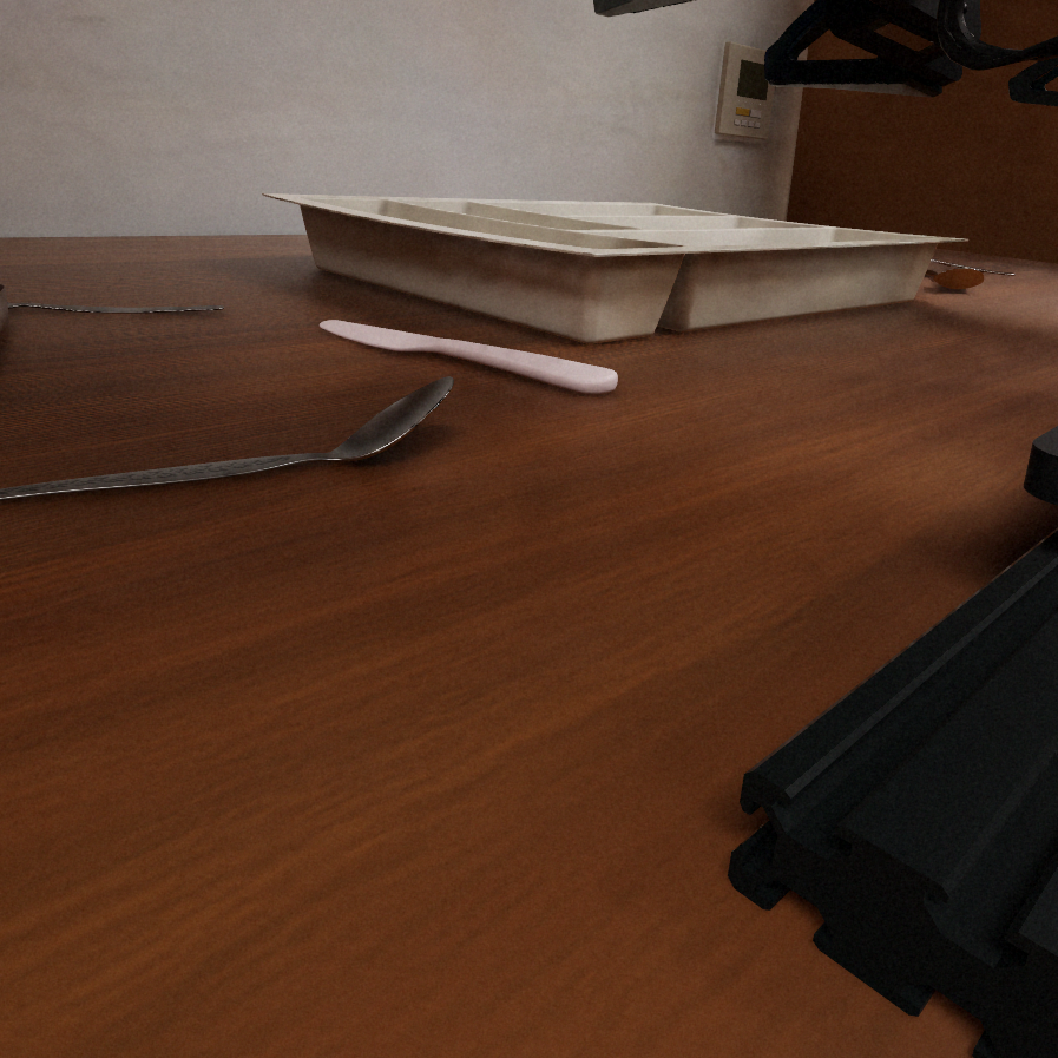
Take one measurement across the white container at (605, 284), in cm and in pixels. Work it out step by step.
True size ≈ 45.6 cm
Edges: (316, 266), (922, 280)
Size in the image = √((922 − 316)² + (280 − 266)²) = 606 px
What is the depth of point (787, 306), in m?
0.573
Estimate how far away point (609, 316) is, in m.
0.453
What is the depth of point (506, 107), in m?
0.999
